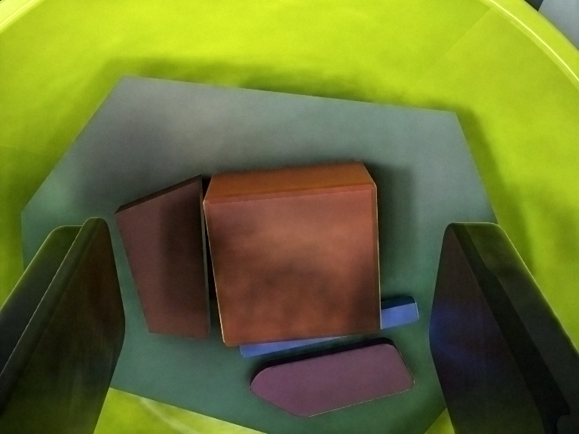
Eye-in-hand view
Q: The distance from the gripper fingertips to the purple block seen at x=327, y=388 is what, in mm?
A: 36mm in a straight line.
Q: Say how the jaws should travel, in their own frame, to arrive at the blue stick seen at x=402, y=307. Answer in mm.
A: It's 22mm to the right, 16mm down and 13mm forward.
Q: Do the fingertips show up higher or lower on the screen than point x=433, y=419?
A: In the 2D image, the fingertips appear higher than point x=433, y=419.
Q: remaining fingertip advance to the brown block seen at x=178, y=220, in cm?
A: It's 1.4cm.
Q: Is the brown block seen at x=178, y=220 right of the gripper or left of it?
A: Hmm, left.
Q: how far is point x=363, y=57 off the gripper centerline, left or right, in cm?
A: 1.6cm to the right, more or less.
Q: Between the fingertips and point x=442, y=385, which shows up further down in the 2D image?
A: In the 2D image, point x=442, y=385 appears further down.
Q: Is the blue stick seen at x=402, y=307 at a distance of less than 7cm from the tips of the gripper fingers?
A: Yes
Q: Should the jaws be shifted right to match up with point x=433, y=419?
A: Yes
